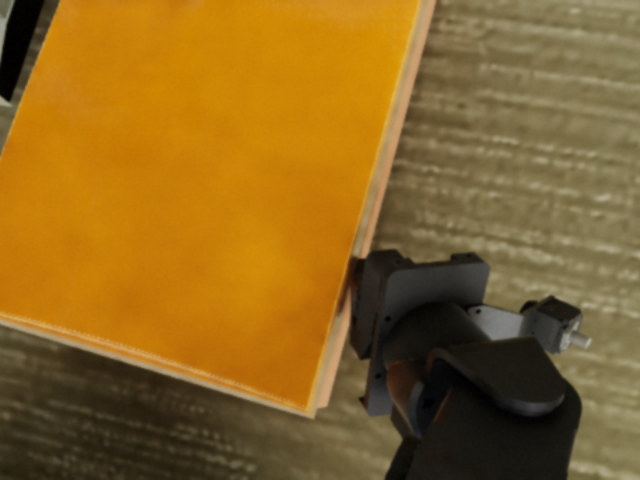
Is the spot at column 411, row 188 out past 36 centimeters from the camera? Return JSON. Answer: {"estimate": true}
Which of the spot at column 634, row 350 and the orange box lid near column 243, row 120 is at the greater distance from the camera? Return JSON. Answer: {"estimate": "spot at column 634, row 350"}
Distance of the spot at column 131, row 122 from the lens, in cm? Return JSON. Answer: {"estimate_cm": 45.0}
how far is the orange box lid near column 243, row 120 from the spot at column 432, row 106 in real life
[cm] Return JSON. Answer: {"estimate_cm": 22.5}
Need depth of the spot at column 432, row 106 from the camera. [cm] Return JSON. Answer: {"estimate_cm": 60.3}
